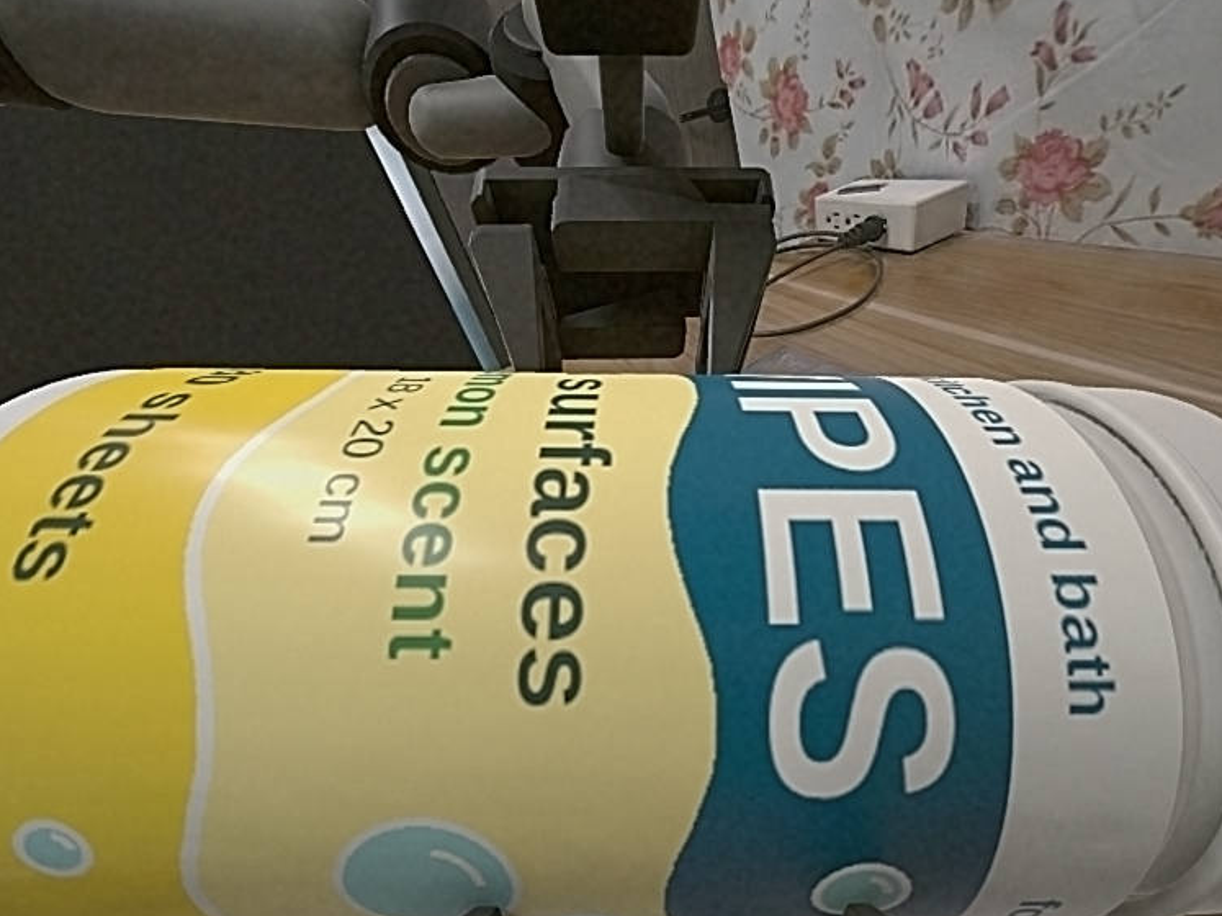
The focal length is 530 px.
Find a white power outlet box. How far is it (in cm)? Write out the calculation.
Position in the image: (907, 221)
Endpoints: (815, 217), (965, 217)
Span in pixels = 965 - 815 = 150 px
Physical span ≈ 15.1 cm
Depth = focal length × physical span / span in pixels = 530 × 15.1 / 150 = 53.4 cm
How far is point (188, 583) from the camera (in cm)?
6.7
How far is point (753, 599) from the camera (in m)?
0.07
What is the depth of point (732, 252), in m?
0.16
